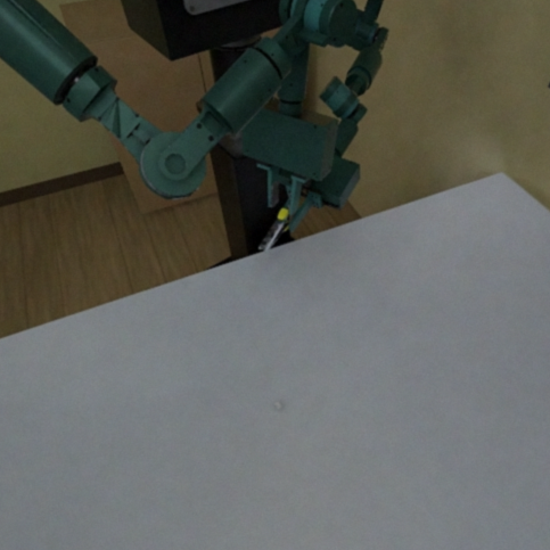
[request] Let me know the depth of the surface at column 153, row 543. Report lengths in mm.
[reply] around 635 millimeters
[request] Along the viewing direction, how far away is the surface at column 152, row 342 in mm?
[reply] around 867 millimeters
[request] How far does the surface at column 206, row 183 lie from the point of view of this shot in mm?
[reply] around 2177 millimeters
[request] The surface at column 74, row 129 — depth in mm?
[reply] around 2185 millimeters
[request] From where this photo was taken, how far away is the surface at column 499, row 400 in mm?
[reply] around 740 millimeters
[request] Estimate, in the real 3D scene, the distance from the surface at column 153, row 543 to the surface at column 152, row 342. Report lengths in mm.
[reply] around 368 millimeters
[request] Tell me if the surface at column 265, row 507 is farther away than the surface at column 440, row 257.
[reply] no
